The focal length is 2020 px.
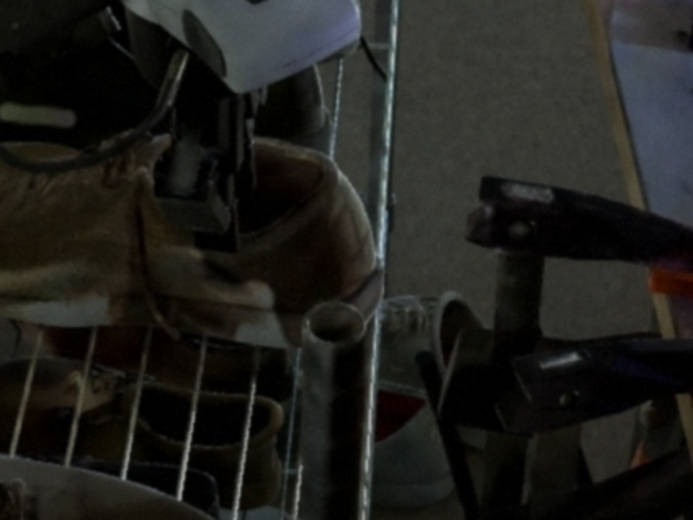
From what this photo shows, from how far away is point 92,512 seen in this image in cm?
94.1

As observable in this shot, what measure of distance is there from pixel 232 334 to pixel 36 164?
271 millimetres

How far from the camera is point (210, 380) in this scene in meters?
1.649

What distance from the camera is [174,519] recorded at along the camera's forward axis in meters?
0.951

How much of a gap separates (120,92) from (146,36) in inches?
10.84

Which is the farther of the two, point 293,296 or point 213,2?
point 293,296

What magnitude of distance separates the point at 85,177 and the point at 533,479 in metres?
0.412

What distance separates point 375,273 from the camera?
1116 mm

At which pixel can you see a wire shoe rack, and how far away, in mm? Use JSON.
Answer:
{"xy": [324, 373], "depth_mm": 706}

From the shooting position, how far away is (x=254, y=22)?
0.852 metres

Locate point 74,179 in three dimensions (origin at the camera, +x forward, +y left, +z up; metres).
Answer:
(1.089, 0.147, 0.044)

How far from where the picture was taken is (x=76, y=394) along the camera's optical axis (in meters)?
1.560

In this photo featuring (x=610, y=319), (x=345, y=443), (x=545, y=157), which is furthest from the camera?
(x=545, y=157)

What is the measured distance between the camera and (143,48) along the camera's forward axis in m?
0.924

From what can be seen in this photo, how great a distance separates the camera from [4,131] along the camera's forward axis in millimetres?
1202

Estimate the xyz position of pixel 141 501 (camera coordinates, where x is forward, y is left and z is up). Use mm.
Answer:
(957, 97, -114)

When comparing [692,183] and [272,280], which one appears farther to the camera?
[272,280]

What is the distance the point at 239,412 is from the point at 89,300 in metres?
0.489
